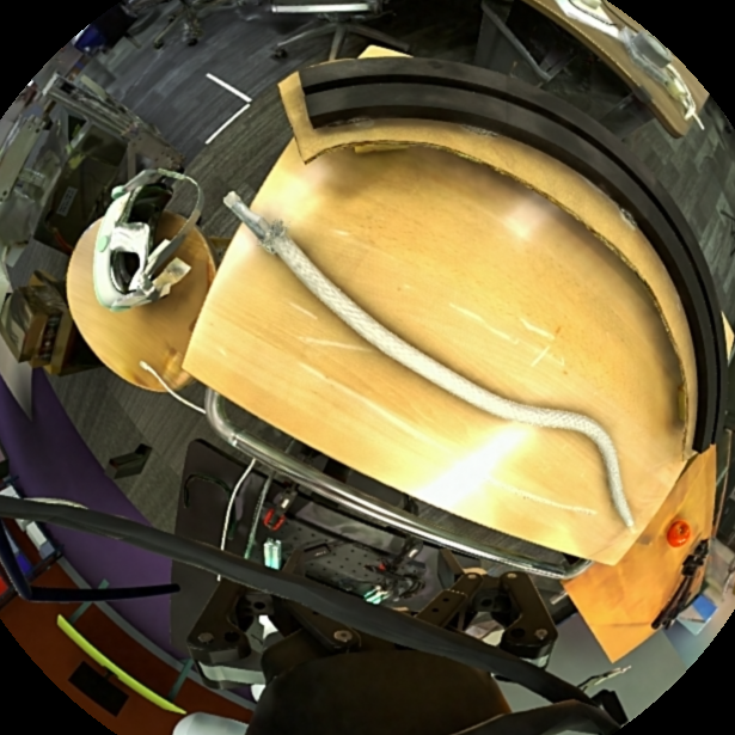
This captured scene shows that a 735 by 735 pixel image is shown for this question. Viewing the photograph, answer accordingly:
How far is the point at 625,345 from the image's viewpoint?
261 mm

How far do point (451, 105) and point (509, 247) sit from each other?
0.468 feet

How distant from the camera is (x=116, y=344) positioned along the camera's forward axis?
16.52 inches

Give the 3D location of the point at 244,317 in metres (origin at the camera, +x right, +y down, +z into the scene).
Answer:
(-0.121, -0.049, 0.280)

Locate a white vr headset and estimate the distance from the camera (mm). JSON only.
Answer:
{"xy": [132, 255], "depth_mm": 341}

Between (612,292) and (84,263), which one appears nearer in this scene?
(612,292)

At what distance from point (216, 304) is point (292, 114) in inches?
7.77

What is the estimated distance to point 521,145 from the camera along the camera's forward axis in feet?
0.615

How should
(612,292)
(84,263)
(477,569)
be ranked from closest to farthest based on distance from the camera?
(477,569) < (612,292) < (84,263)

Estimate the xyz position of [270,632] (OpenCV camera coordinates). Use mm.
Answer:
(-157, 434, 346)

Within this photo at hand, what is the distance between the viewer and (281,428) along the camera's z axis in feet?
0.971

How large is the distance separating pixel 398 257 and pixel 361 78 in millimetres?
169

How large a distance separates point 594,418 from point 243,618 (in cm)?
36.9

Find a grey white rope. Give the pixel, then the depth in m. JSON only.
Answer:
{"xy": [540, 416], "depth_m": 0.262}

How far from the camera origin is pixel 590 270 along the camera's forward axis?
0.251 meters

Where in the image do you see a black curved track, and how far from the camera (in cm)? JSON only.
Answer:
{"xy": [628, 206], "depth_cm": 17.8}

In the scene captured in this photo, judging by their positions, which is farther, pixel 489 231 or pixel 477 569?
pixel 489 231

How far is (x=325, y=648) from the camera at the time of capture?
76mm

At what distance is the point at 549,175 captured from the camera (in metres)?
0.191

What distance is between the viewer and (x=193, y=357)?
290 millimetres
